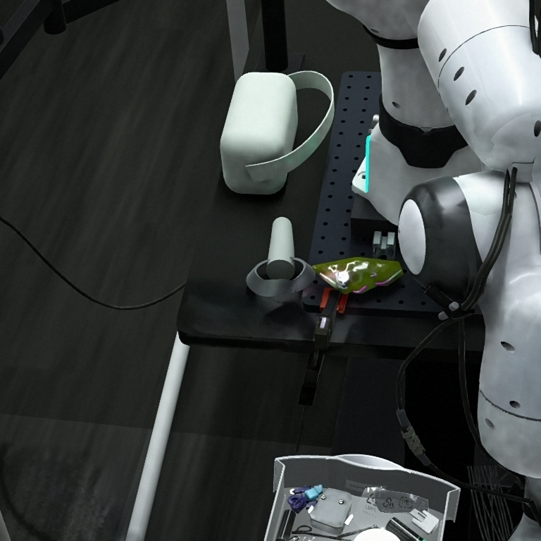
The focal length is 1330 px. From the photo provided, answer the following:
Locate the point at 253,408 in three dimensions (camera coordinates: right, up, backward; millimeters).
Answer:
(-32, -265, -2549)

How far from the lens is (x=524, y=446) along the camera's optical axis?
1.176 m

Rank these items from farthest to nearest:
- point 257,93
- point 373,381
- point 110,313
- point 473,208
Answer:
point 110,313
point 373,381
point 257,93
point 473,208

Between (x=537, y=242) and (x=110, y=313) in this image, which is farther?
(x=110, y=313)

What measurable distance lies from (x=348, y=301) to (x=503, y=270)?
378mm

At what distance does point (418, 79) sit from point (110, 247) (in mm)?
1580

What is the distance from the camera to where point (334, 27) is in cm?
195.1

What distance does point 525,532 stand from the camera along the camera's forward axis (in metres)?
1.366

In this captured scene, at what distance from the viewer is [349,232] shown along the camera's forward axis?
5.285 ft

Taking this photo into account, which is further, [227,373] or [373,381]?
[227,373]

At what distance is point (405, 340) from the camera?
4.899ft

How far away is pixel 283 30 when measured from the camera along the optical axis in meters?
1.820

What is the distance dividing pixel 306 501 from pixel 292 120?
63.4 cm

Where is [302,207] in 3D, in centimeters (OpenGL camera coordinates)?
(4.0, 7.9, -166.9)

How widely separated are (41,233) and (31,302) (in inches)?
8.45

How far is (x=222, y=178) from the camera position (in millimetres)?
1720

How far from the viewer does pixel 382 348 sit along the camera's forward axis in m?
1.494

